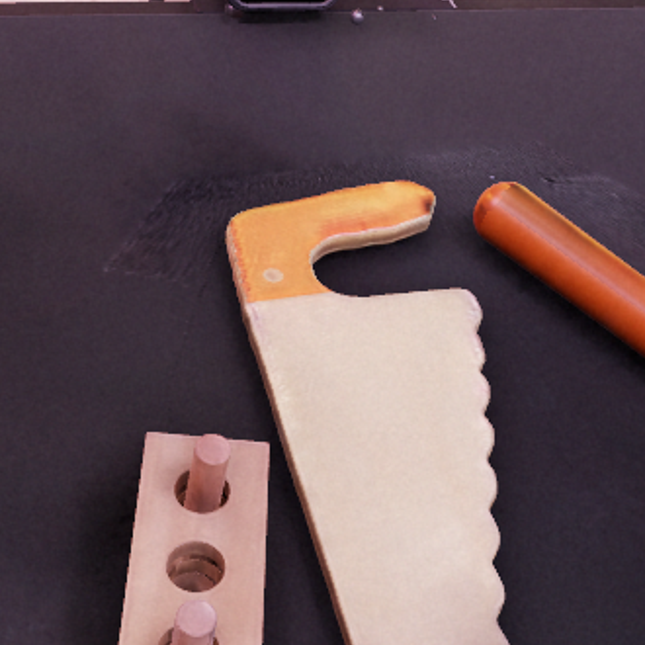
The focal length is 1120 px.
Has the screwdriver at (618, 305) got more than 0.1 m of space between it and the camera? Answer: yes
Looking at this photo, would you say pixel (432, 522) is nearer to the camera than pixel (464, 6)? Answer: yes
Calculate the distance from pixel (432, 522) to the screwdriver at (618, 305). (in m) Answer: 0.102
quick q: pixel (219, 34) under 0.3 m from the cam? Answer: no
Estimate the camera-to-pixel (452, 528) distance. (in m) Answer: 0.276
